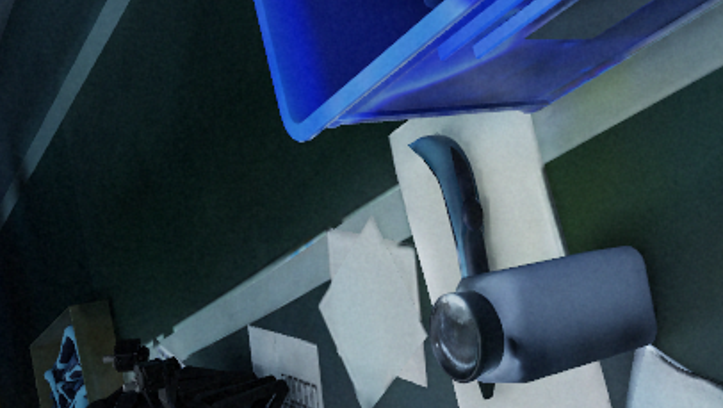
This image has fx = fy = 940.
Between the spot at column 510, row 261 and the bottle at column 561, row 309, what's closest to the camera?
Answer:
The bottle at column 561, row 309 is the nearer one.
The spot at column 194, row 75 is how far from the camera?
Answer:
45.1 inches or so.
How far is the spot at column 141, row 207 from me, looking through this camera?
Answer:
54.4 inches from the camera.
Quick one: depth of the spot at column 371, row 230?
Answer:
It's about 32.0 inches away.
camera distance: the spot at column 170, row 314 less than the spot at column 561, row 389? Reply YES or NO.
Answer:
NO
